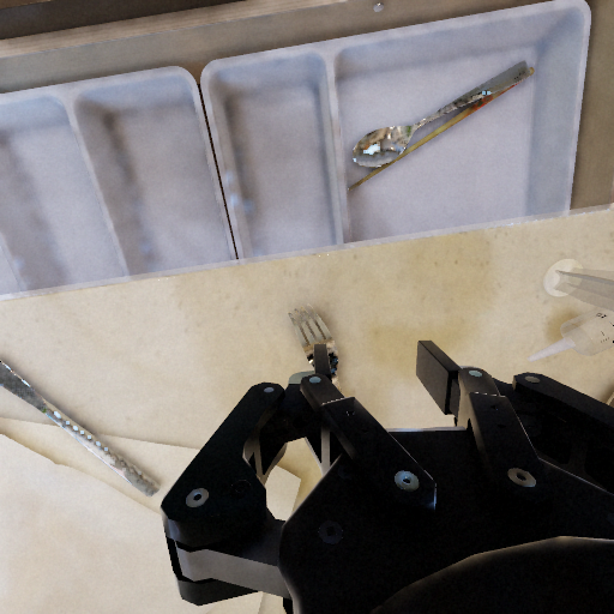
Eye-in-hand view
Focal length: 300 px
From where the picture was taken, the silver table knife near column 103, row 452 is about 257 mm away.
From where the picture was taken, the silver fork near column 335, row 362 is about 239 mm away.
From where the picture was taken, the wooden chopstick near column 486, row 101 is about 327 mm away.
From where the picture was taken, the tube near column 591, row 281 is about 200 mm away.
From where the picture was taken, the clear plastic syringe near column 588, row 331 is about 219 mm away.
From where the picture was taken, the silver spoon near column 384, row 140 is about 342 mm away.
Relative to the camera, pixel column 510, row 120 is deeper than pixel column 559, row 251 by 115 mm.
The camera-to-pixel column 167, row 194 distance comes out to 355 mm.
